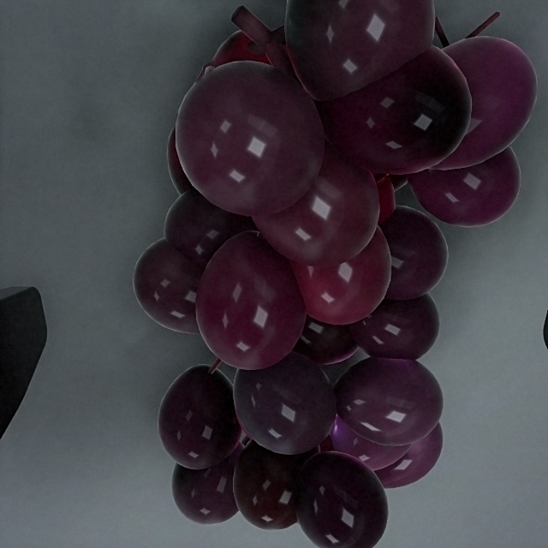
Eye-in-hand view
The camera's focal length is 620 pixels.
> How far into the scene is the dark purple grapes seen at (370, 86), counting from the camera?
0.072 m
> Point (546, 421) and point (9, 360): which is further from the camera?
point (546, 421)
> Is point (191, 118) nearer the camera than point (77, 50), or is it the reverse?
point (191, 118)
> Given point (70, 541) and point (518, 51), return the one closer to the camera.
point (518, 51)
